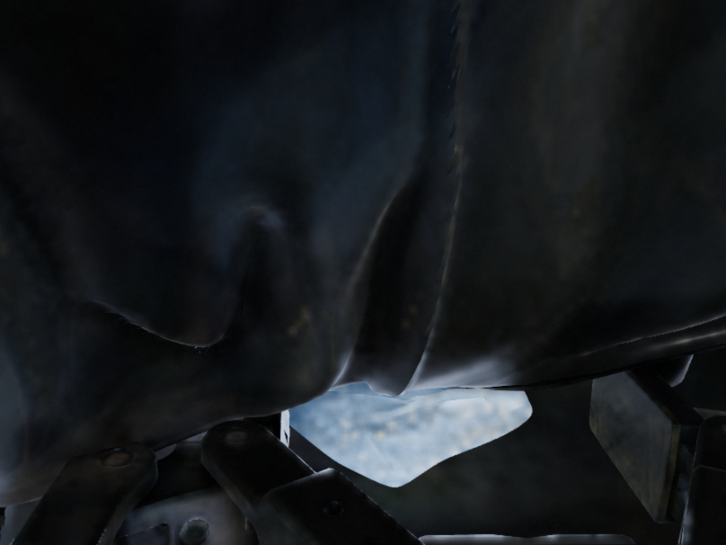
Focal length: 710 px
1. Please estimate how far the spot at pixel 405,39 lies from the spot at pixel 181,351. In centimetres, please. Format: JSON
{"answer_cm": 6.4}
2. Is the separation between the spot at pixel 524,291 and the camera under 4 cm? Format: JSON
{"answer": false}
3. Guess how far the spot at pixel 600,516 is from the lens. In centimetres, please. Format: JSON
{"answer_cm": 22.5}
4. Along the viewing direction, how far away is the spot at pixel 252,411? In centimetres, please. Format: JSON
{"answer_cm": 12.2}
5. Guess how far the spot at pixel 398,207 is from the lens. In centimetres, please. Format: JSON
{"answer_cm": 8.9}
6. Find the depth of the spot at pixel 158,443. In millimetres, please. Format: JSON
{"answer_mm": 119}
